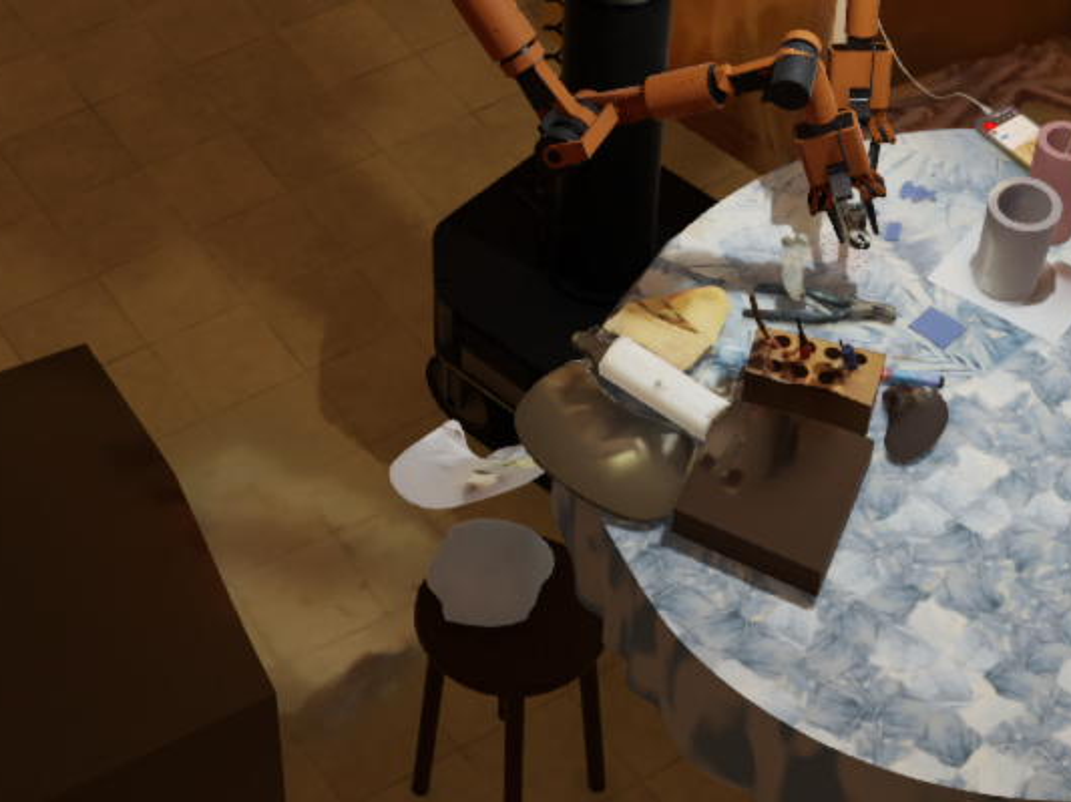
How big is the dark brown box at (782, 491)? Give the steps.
Physical span ~ 21.3 cm
Endpoints: (697, 455), (847, 519)
Apparent span = sqrt((847 - 697)**2 + (519 - 455)**2) = 163 px
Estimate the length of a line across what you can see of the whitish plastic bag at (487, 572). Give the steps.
Physical span ~ 16.0 cm
Endpoints: (463, 623), (513, 522)
Apparent span = sqrt((513 - 463)**2 + (623 - 522)**2) = 113 px
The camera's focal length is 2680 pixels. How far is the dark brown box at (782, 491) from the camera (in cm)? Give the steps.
Depth = focal length * physical span / apparent span = 2680 * 21.3 / 163 = 350.2 cm
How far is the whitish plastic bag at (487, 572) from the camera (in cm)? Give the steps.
Depth = focal length * physical span / apparent span = 2680 * 16.0 / 113 = 379.5 cm
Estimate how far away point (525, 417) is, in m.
3.550
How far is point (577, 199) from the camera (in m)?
4.061
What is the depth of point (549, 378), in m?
3.594
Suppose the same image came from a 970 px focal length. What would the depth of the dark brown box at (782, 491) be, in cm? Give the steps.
Depth = focal length * physical span / apparent span = 970 * 21.3 / 163 = 126.8 cm
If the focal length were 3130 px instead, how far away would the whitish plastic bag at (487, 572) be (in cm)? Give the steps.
Depth = focal length * physical span / apparent span = 3130 * 16.0 / 113 = 443.2 cm
